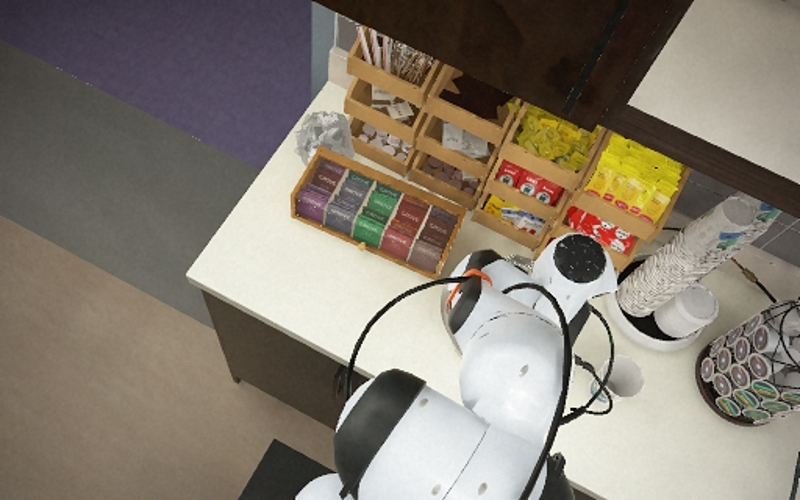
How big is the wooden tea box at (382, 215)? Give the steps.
True size: about 34.6 cm
Edges: (298, 180), (451, 245)
Apparent size = sqrt((451 - 298)^2 + (245 - 180)^2) = 166 px
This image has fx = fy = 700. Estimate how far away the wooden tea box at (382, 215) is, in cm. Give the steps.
Distance from the camera = focal length * true size / apparent size = 700 * 34.6 / 166 = 145.9 cm
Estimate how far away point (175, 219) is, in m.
2.46
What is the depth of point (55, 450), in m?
2.08
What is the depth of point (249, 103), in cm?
271.1
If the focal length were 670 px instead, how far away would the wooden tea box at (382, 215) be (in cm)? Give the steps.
Distance from the camera = focal length * true size / apparent size = 670 * 34.6 / 166 = 139.7 cm
